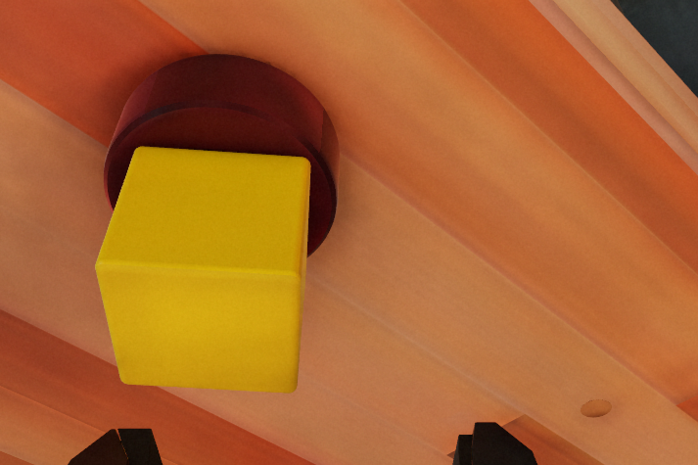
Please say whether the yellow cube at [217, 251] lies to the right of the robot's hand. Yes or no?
no
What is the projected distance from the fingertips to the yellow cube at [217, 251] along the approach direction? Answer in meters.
0.017
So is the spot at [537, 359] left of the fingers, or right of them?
right
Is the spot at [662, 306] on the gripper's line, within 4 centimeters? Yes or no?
no
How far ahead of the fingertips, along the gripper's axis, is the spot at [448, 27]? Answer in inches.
2.3
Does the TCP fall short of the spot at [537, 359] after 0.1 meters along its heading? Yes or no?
no
